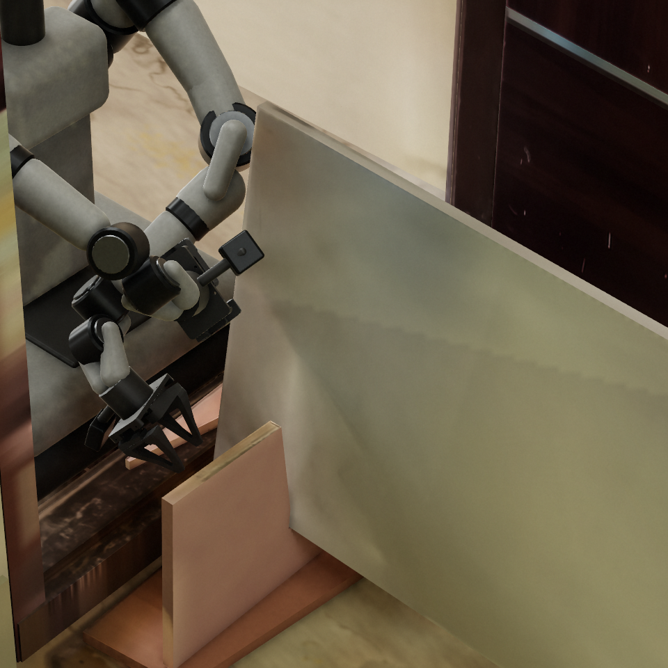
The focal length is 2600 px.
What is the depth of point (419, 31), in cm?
412.1
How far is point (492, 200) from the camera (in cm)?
391.3
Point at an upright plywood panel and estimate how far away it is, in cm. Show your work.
Location: (248, 595)
Edges: (94, 647), (289, 517)
Size in the image = √((289 − 94)² + (647 − 517)²) = 234 px
True size ≈ 31.1 cm
Distance = focal length × true size ÷ size in the image = 2600 × 31.1 ÷ 234 = 345.6 cm
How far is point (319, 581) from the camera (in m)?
3.541
